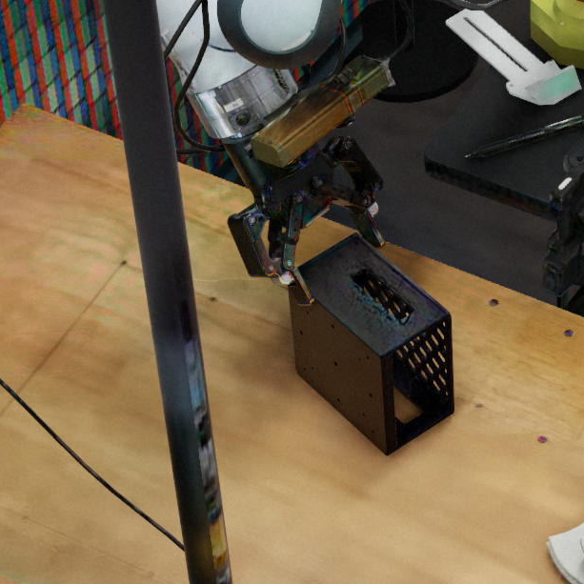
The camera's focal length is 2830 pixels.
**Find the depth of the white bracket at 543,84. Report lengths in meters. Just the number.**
2.84

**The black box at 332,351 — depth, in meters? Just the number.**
2.51

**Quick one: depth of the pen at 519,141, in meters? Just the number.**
2.81

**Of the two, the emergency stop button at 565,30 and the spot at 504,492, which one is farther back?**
emergency stop button at 565,30

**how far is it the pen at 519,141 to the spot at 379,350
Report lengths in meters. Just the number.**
0.46

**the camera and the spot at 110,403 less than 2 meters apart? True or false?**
False.

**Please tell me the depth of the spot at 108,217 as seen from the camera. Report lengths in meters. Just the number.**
2.76

